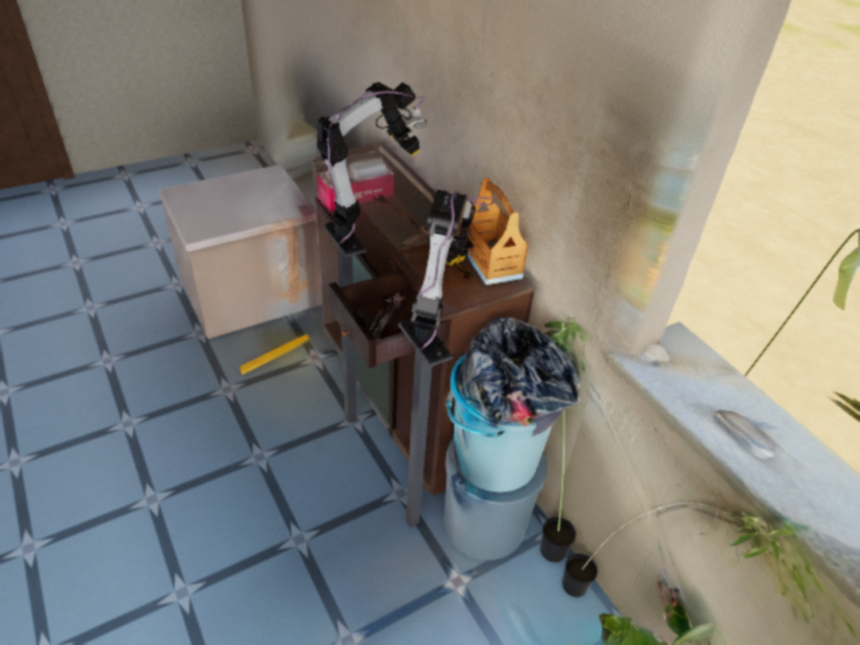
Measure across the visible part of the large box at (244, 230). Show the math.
Physical size ≈ 80.6 cm
Edge pixels: (230, 174), (267, 321)
Size in the image = √((267 − 230)² + (321 − 174)²) = 152 px
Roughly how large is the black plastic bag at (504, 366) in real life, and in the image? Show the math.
Physical size ≈ 38.0 cm
Edge pixels: (474, 336), (557, 419)
Size in the image = √((557 − 474)² + (419 − 336)²) = 117 px
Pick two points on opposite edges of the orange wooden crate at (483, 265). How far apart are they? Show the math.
Physical size ≈ 32.3 cm
Edge pixels: (497, 187), (497, 281)
Size in the image = 281 − 187 = 94 px
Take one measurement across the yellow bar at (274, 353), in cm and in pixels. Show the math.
Physical size ≈ 39.3 cm
Edge pixels: (240, 370), (308, 337)
Size in the image = √((308 − 240)² + (370 − 337)²) = 76 px
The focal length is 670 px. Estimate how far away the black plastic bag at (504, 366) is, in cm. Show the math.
Distance from the camera = focal length × physical size ÷ size in the image = 670 × 38.0 ÷ 117 = 217.6 cm
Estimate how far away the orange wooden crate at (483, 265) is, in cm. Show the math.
Distance from the camera = focal length × physical size ÷ size in the image = 670 × 32.3 ÷ 94 = 230.2 cm
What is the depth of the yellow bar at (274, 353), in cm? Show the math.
Distance from the camera = focal length × physical size ÷ size in the image = 670 × 39.3 ÷ 76 = 346.5 cm
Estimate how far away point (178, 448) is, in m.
3.01
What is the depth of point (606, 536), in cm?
247.9
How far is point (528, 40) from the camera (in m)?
2.06
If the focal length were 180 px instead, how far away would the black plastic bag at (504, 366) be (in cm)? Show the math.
Distance from the camera = focal length × physical size ÷ size in the image = 180 × 38.0 ÷ 117 = 58.5 cm
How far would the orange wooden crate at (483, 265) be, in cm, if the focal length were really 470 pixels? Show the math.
Distance from the camera = focal length × physical size ÷ size in the image = 470 × 32.3 ÷ 94 = 161.5 cm
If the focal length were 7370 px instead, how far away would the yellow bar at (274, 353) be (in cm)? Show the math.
Distance from the camera = focal length × physical size ÷ size in the image = 7370 × 39.3 ÷ 76 = 3811.1 cm
